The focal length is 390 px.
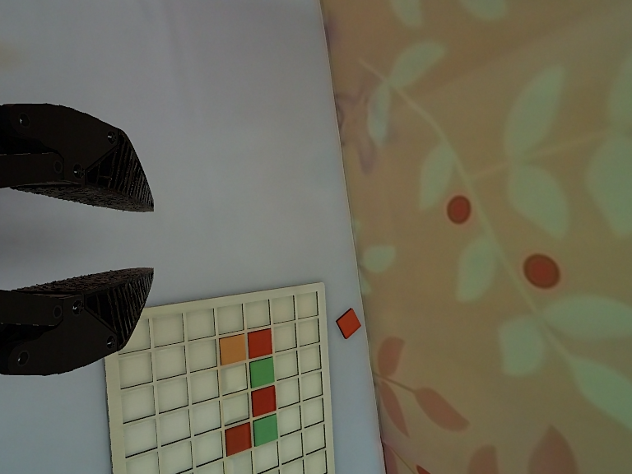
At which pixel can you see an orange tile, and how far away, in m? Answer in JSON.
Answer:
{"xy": [235, 346], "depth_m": 0.365}

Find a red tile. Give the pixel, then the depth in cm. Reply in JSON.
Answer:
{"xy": [265, 399], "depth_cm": 38.2}

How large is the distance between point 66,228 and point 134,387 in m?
0.143

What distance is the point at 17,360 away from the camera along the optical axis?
0.311 feet

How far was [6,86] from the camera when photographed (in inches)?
10.67

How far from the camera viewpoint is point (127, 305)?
0.151 metres

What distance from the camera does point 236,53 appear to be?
14.68 inches

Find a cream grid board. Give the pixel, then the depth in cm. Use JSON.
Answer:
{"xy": [165, 403], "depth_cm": 33.2}

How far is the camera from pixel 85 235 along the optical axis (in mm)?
299

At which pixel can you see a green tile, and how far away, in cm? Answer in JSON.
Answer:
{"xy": [269, 426], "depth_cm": 38.5}

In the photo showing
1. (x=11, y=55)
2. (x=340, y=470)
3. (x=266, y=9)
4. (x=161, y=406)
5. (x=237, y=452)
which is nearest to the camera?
(x=11, y=55)

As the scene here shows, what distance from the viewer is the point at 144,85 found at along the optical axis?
325mm

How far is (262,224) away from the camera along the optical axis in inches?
15.28

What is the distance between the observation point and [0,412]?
0.880 ft

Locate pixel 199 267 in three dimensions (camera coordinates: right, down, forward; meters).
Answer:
(-0.109, 0.028, 0.352)

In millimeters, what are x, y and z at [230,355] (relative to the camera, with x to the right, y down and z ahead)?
(-82, 112, 362)

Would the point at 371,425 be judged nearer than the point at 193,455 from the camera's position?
No

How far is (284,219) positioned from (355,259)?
0.104 metres

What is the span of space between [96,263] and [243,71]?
0.742 ft

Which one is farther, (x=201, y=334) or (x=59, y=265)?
(x=201, y=334)

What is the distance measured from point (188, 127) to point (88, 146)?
0.775 ft
